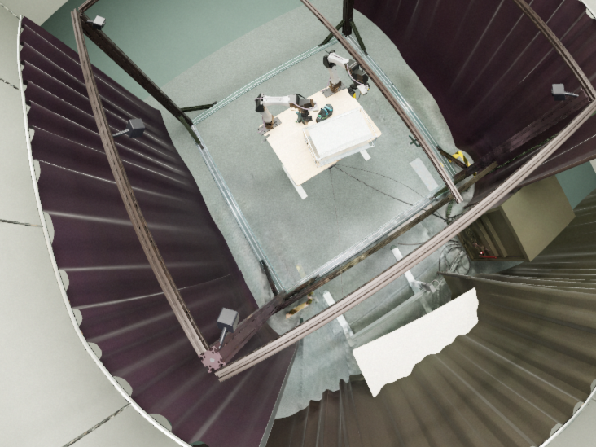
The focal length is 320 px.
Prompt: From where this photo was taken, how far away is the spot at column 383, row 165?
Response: 2.97 m.

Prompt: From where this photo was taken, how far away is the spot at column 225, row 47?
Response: 3.29 m.

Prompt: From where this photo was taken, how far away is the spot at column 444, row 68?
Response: 2.60 m.

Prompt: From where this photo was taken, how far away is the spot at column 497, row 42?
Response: 1.75 m.

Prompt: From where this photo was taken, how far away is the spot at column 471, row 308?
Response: 2.13 m.

